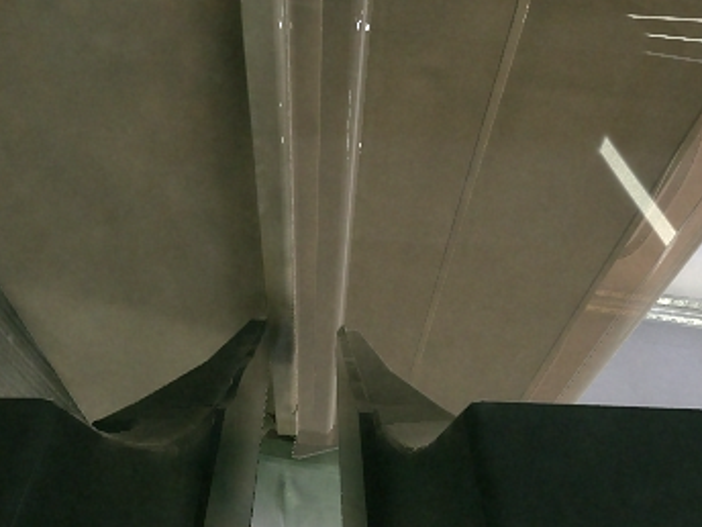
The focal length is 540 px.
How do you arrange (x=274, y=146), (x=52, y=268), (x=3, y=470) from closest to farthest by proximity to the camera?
(x=3, y=470)
(x=274, y=146)
(x=52, y=268)

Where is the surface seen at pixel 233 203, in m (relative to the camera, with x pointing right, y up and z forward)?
(-0.027, 0.014, 0.121)

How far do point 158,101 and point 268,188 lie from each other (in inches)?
1.10

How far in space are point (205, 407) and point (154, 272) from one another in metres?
0.075

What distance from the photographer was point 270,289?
130 millimetres

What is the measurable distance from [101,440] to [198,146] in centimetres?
8.3

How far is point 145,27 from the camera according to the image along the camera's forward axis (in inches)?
3.77

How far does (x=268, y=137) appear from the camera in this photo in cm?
9.9

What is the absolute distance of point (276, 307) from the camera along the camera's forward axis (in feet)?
0.444

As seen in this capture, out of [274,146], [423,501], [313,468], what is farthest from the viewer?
[313,468]

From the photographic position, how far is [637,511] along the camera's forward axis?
0.033m

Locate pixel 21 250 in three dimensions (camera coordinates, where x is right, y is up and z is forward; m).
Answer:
(-0.099, 0.004, 0.156)

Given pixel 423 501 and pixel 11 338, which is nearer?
pixel 423 501

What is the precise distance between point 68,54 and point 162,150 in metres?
0.024

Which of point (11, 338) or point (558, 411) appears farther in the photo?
point (11, 338)

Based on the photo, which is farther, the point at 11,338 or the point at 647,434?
the point at 11,338

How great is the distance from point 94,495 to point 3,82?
0.354 ft

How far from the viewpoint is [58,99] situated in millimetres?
112

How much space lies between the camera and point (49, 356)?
0.671 ft

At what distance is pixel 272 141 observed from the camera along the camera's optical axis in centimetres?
10.0

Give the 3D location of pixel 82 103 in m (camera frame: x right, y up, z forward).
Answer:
(-0.056, 0.034, 0.111)

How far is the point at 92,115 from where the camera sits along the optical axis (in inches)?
4.44

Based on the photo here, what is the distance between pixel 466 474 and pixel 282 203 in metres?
0.082
